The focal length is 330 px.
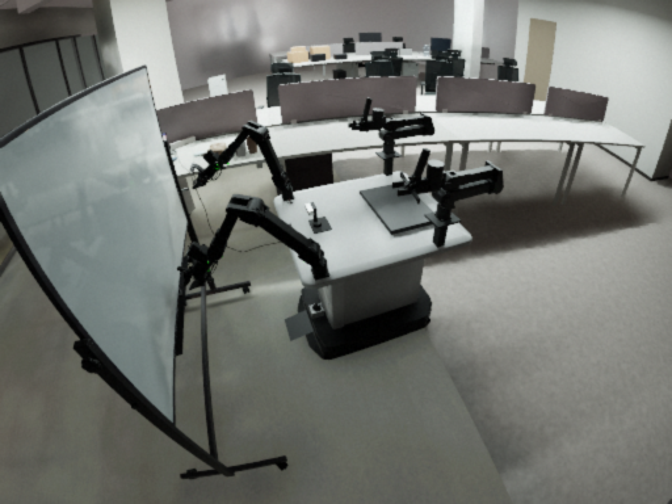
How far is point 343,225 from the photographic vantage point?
1.491 m

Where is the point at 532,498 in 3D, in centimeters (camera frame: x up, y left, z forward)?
(-116.0, -92.5, 103.9)

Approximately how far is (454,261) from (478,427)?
125.4cm

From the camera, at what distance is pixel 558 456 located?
45.94 inches

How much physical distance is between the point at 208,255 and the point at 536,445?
70.30 inches

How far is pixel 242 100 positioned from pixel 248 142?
602mm

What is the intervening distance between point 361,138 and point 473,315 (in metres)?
1.442

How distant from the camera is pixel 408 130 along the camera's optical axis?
1681 millimetres

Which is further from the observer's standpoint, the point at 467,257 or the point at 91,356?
the point at 467,257

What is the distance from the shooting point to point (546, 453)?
1.195 meters

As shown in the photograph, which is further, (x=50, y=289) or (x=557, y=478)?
(x=557, y=478)

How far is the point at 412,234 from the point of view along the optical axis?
141.6cm

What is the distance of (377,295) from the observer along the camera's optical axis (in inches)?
67.91

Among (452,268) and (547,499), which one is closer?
(547,499)

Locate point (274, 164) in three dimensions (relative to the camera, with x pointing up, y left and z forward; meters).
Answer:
(0.428, 0.299, 1.551)

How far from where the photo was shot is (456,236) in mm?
1388

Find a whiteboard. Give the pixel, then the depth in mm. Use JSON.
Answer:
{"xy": [78, 236], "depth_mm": 576}

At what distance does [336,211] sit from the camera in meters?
1.575
